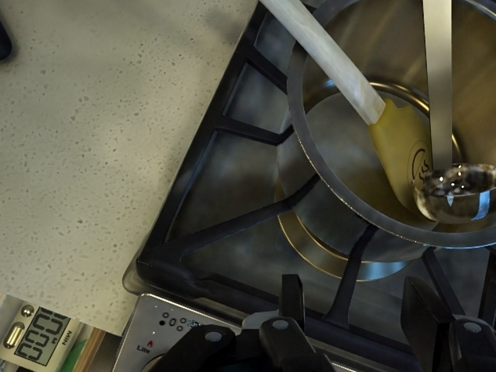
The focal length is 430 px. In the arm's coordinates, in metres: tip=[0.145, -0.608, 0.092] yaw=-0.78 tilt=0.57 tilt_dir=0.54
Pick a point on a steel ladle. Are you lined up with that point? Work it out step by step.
Steel ladle: pixel (483, 192)
Going straight down, the gripper lands at: (286, 316)
Gap right in the image ≈ 0.102 m
Gap up in the image ≈ 0.067 m
Image right, in the arm's axes = (cos(yaw), sin(yaw)) = (cos(-0.78), sin(-0.78)) = (0.711, -0.703)
Image up, in the arm's axes = (-sin(yaw), cos(yaw)) = (0.703, 0.711)
Move = gap right × image right + gap up × image up = 0.102 × (0.711, -0.703) + 0.067 × (0.703, 0.711) = (0.120, -0.024) m
Goal = tip + move = (0.145, -0.608) + (0.120, -0.024) = (0.265, -0.632) m
Length of the move = √(0.120² + (-0.024)²) = 0.122 m
Lined up (within 0.02 m)? 0.122 ≥ 0.02, so no
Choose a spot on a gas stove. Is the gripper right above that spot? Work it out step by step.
Gas stove: pixel (168, 269)
Going straight down, the gripper lands at: (286, 316)
Gap right in the image ≈ -0.083 m
Gap up in the image ≈ 0.029 m
Image right, in the arm's axes = (cos(yaw), sin(yaw)) = (cos(-0.78), sin(-0.78)) = (0.711, -0.703)
Image up, in the arm's axes = (-sin(yaw), cos(yaw)) = (0.703, 0.711)
Move = gap right × image right + gap up × image up = -0.083 × (0.711, -0.703) + 0.029 × (0.703, 0.711) = (-0.039, 0.079) m
Goal = tip + move = (0.145, -0.608) + (-0.039, 0.079) = (0.106, -0.529) m
Length of the move = √((-0.039)² + 0.079²) = 0.088 m
Lined up (within 0.02 m)? 0.088 ≥ 0.02, so no
